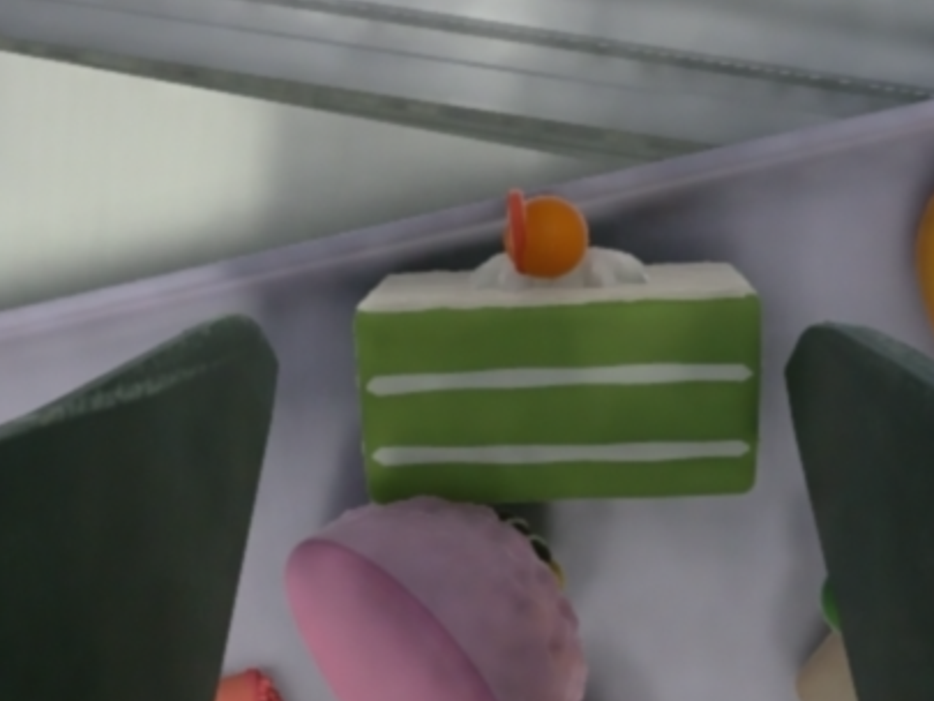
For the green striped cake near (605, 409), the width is 2.5 inches.
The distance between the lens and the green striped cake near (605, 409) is 5.9 inches.
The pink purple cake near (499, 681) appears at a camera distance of 5.3 inches.
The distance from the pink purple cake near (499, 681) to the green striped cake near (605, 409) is 1.8 inches.
